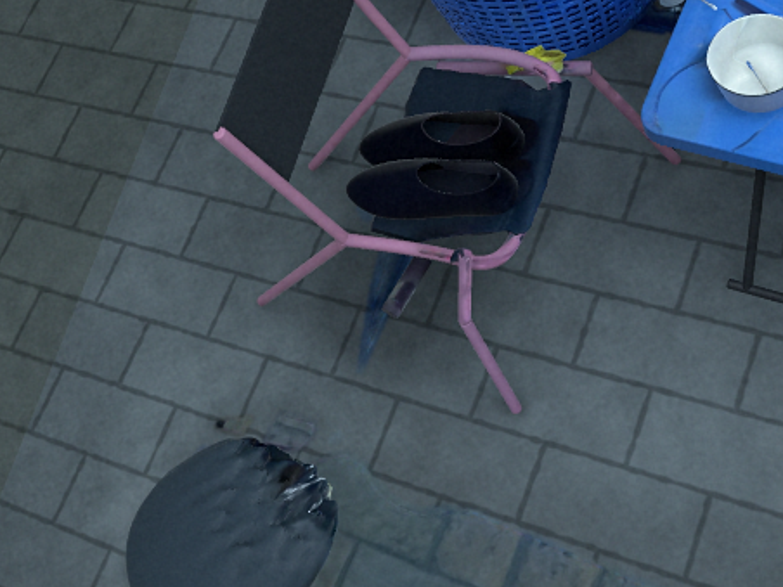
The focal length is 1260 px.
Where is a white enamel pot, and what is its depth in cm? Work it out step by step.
Position in the image: (775, 63)
Edges: (757, 14), (757, 112)
Size in pixels = 112 - 14 = 98 px
True size ≈ 11.7 cm
Depth = focal length * true size / size in pixels = 1260 * 11.7 / 98 = 150.4 cm
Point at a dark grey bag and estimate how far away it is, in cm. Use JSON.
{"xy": [203, 513], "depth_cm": 194.6}
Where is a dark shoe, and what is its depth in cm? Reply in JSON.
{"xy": [380, 187], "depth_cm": 178.5}
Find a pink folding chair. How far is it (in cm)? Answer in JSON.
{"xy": [252, 108], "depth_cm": 163.1}
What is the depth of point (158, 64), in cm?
255.4
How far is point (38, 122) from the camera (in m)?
2.592
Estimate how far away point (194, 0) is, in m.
2.602
